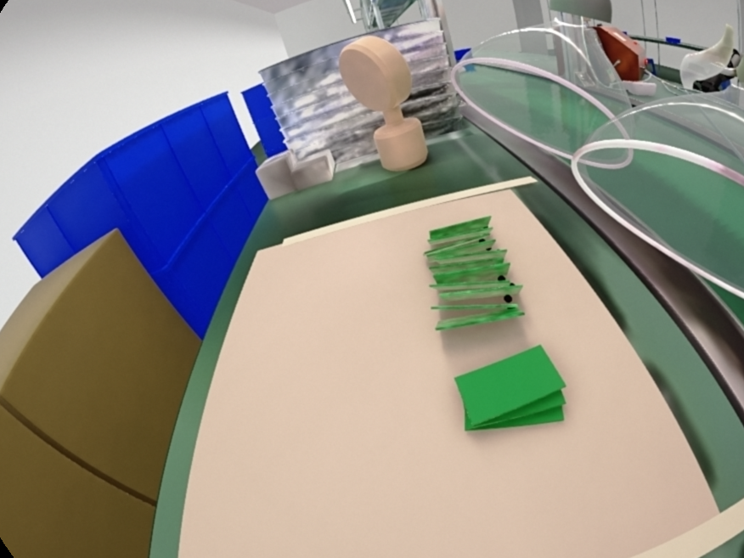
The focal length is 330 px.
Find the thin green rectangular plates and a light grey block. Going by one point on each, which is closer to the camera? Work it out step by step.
Thin green rectangular plates: at (458, 273), depth ~ 21.9 cm
Light grey block: at (272, 177), depth ~ 46.9 cm
Depths: 21.9 < 46.9
Closer to the camera: thin green rectangular plates
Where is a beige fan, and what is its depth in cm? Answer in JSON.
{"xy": [369, 82], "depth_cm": 37.3}
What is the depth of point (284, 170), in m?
0.465
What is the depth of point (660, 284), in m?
0.189
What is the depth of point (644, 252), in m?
0.216
